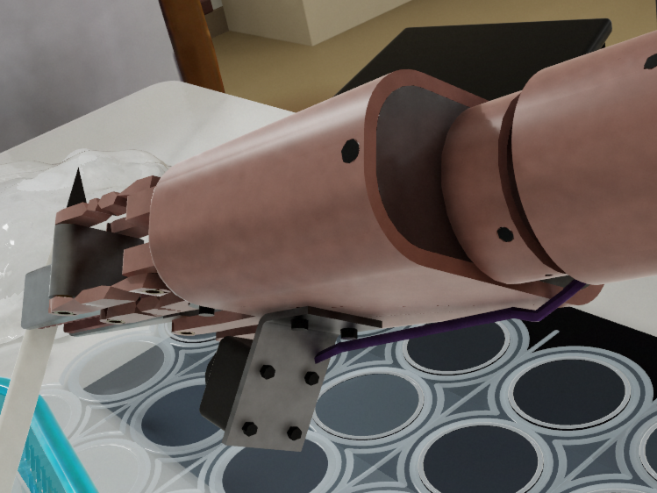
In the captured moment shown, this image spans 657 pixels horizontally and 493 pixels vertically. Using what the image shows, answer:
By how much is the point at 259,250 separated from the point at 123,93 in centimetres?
104.4

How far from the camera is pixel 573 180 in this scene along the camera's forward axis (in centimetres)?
20.8

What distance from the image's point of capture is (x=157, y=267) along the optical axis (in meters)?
0.273

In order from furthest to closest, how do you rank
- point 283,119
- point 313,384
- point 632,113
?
point 313,384
point 283,119
point 632,113

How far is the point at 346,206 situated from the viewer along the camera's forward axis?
0.222 m

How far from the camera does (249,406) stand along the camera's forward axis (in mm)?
285

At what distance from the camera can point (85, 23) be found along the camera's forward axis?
1.186m

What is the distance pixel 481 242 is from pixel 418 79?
3.8cm

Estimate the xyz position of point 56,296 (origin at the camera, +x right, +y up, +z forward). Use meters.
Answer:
(-0.081, -0.015, 0.315)

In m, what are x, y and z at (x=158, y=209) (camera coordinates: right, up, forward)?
(-0.044, 0.010, 0.273)

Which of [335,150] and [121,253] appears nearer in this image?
[335,150]

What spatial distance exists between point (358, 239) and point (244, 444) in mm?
88

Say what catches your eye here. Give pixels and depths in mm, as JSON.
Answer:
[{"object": "white stick", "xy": [20, 405], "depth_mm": 392}]

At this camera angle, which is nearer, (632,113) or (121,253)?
(632,113)

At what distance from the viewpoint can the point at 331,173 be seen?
22.5 centimetres

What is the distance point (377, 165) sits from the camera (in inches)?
8.69

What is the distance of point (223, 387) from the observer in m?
0.290

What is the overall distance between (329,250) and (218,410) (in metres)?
0.079
